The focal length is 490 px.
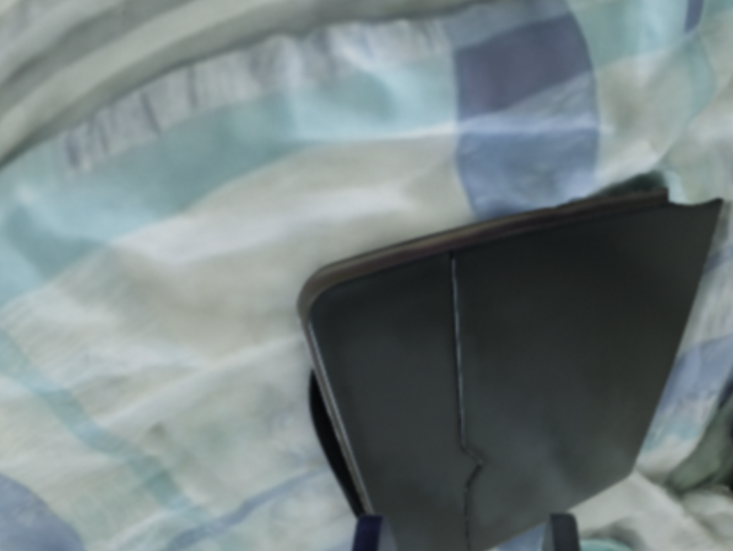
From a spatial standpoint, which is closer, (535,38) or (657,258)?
(535,38)

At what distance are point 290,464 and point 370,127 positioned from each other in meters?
0.169

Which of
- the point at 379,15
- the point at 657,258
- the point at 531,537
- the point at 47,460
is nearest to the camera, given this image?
the point at 379,15

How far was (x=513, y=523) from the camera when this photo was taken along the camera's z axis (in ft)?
1.026

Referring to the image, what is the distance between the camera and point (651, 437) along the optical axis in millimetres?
339

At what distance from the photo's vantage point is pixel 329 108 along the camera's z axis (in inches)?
5.60

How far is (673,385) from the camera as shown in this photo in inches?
11.86

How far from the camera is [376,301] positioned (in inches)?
7.23

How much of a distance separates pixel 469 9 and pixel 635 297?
0.173 meters

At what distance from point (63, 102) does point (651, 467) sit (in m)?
0.485

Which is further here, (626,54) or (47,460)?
(47,460)

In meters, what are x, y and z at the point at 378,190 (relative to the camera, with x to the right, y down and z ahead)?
(0.003, -0.029, 0.164)

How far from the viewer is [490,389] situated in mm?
227

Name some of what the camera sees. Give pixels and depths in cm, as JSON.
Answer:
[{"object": "black tablet", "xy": [503, 390], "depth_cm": 23.1}]

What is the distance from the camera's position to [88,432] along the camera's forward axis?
0.565 ft

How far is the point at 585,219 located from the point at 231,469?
0.204 meters

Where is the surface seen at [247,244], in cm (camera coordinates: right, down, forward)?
(-4.1, -1.1, 16.5)

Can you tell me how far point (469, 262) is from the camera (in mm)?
187
